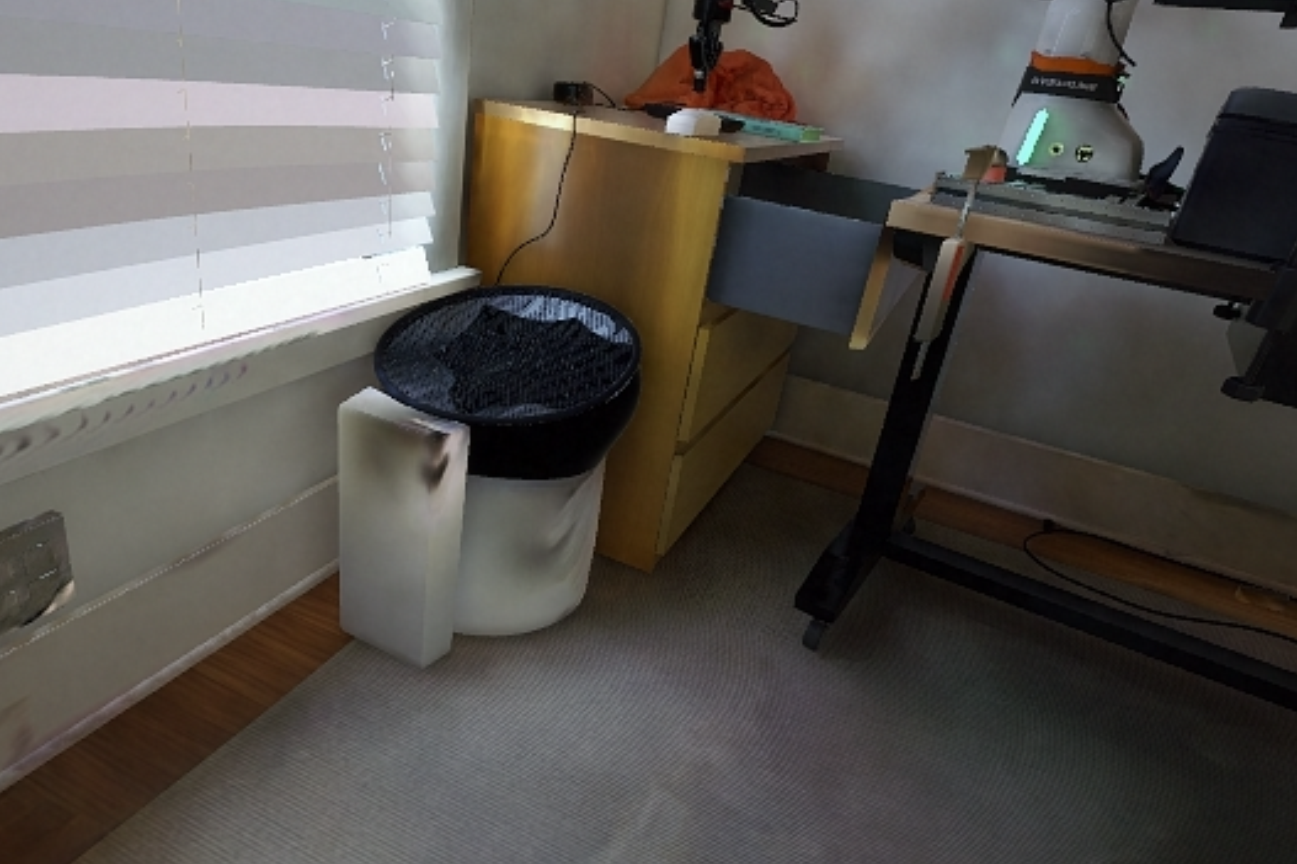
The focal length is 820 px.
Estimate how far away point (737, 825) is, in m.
1.051
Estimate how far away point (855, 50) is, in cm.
186.1
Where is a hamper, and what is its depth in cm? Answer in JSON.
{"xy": [554, 528], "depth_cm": 125.3}
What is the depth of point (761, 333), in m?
1.701
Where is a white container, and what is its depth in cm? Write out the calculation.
Location: (412, 542)
Endpoints: (340, 523), (459, 533)
Apparent size = sqrt((459 - 340)^2 + (533 - 523)^2) = 119 px
True size ≈ 17.9 cm
Depth = focal length * true size / apparent size = 820 * 17.9 / 119 = 123.3 cm
